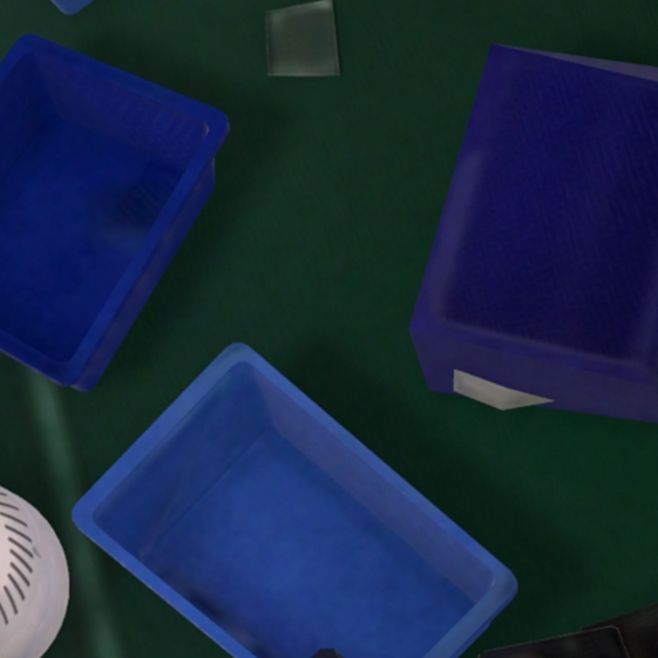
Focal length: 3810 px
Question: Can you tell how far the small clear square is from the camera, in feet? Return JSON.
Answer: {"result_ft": 5}

